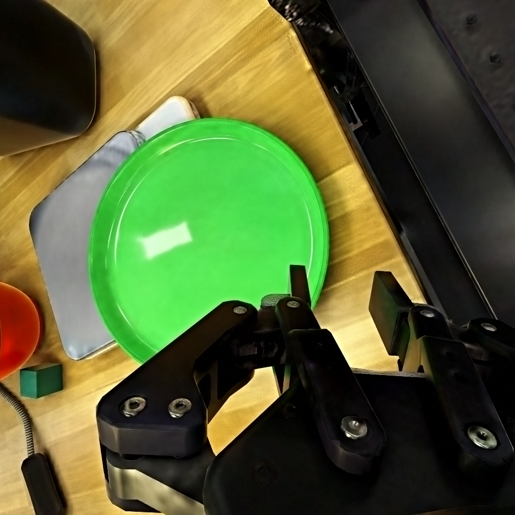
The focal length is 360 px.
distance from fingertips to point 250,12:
22cm.
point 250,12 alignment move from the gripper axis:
Left by 5cm, up by 15cm.
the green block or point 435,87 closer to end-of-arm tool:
Point 435,87.
